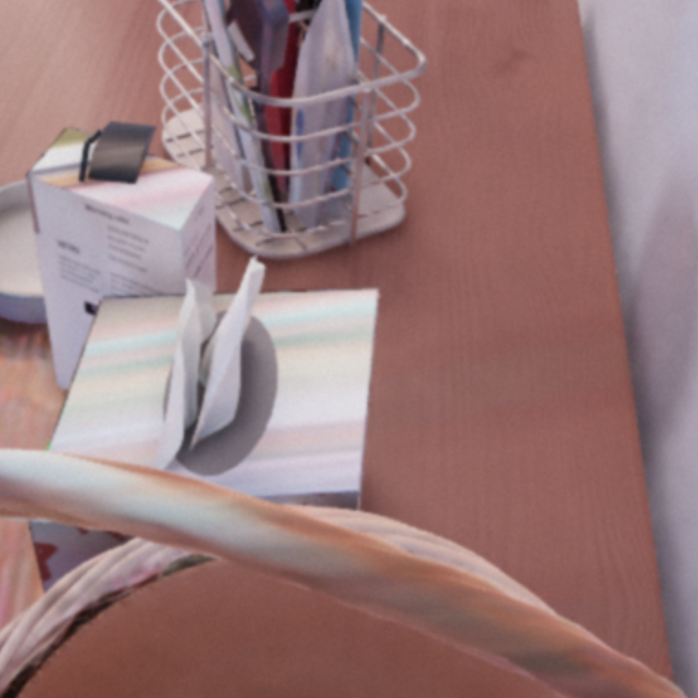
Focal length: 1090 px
Identify the one closer to the camera: the white tissue near (x=186, y=357) or the wire desk organizer near (x=368, y=212).
=> The white tissue
From the camera, how far is the dark utensil handle near (x=247, y=28)? [centimetres]
=> 50.5 cm
Estimate the distance from the camera to the grey pointed slab near (x=327, y=35). [centimetres]
=> 55.1 cm
Need the closer of pixel (x=551, y=226) and pixel (x=245, y=10) to the camera.
=> Pixel (x=245, y=10)
In three-dimensional space, how far apart are pixel (x=254, y=230) and the white tissue near (x=186, y=357)? [centimetres]
=> 23.2 cm
What's the distance to pixel (x=537, y=581) from the camera position? [centimetres]
=> 47.5 cm
Checking: how far is pixel (x=17, y=399) from my camera right now? [centimetres]
=> 52.1 cm
